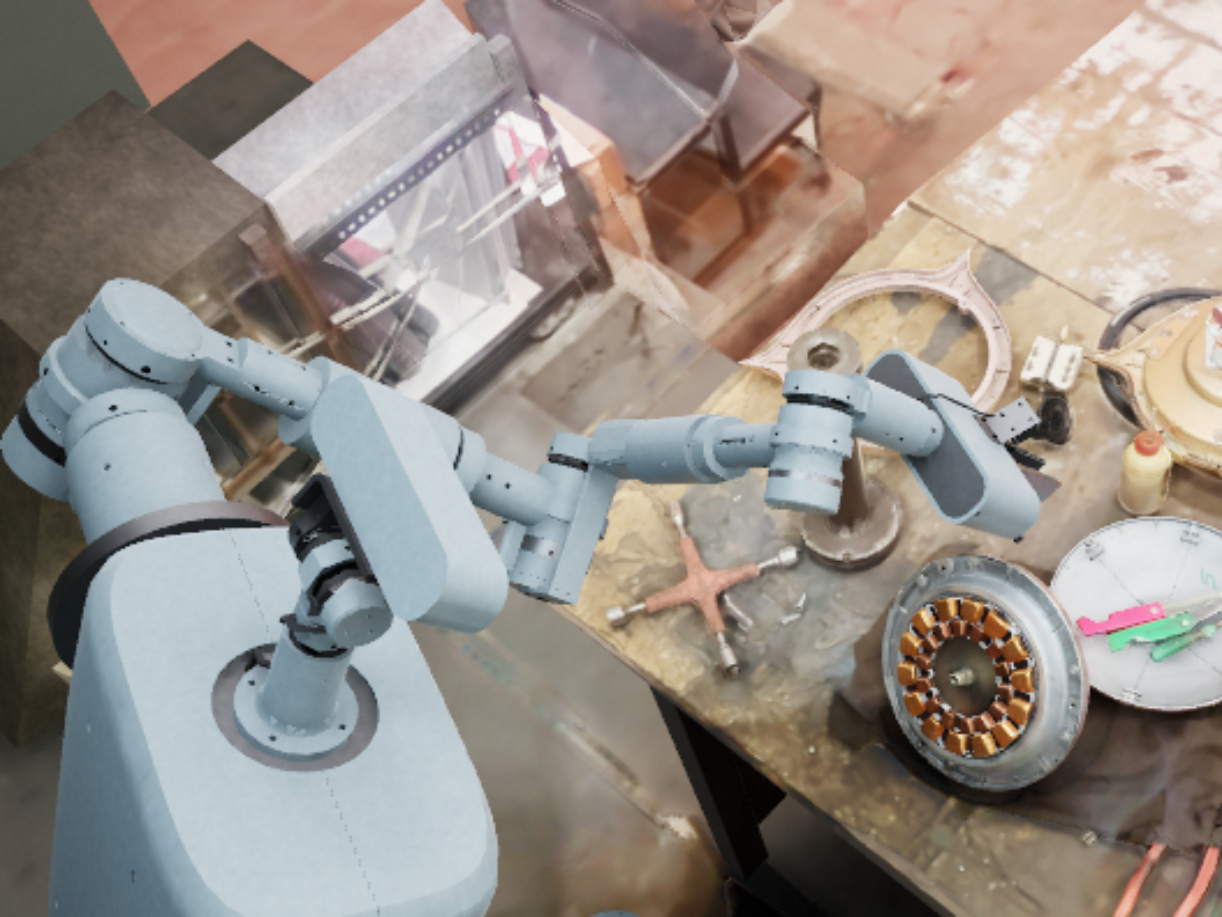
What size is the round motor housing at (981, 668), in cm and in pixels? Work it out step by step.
True span ~ 20.9 cm
Edges: (901, 588), (1067, 754)
Apparent span = sqrt((1067 - 901)**2 + (754 - 588)**2) = 235 px
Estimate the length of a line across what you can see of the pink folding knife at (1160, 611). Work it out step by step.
True span ~ 11.7 cm
Edges: (1080, 627), (1207, 603)
Apparent span = sqrt((1207 - 1080)**2 + (627 - 603)**2) = 129 px
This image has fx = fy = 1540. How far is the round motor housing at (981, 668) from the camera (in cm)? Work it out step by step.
Depth = focal length * true span / apparent span = 1540 * 20.9 / 235 = 137.0 cm
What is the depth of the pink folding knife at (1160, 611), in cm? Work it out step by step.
Depth = focal length * true span / apparent span = 1540 * 11.7 / 129 = 139.7 cm
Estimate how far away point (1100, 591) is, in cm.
142.9
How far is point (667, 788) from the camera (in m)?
2.327
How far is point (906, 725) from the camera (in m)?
1.402
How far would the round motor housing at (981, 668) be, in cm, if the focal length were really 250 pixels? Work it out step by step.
Depth = focal length * true span / apparent span = 250 * 20.9 / 235 = 22.2 cm
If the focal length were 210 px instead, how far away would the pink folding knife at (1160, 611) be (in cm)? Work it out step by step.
Depth = focal length * true span / apparent span = 210 * 11.7 / 129 = 19.0 cm
